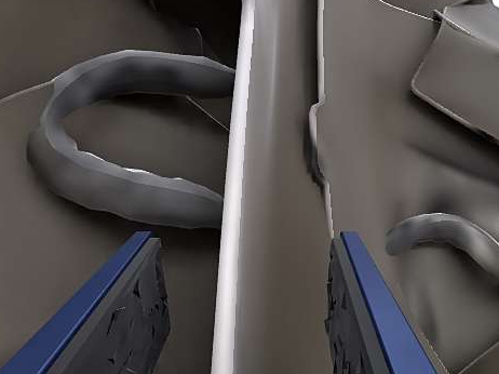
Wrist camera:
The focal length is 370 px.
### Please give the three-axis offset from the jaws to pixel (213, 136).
left by 3cm; up by 2cm; forward by 11cm

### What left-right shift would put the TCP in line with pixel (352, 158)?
right by 5cm

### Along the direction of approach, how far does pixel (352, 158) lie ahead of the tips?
approximately 13cm

